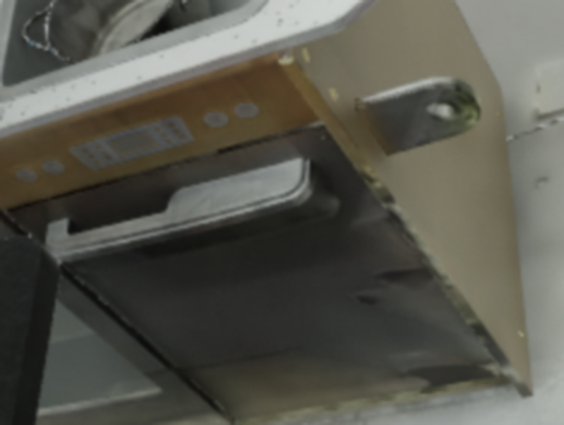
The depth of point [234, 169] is 101 cm.
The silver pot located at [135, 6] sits 108 cm from the camera.
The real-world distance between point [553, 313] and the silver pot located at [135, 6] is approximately 55 cm.
